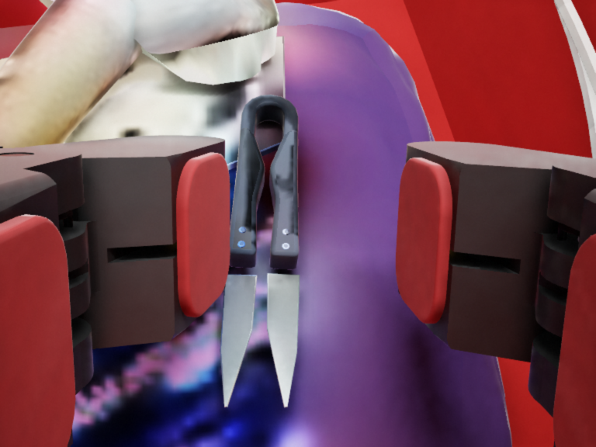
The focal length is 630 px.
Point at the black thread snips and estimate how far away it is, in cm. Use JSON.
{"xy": [282, 191], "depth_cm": 19.6}
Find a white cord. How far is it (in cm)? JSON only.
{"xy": [570, 15], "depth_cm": 16.7}
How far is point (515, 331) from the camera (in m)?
0.122
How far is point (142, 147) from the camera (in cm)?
13.6
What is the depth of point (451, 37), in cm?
28.2
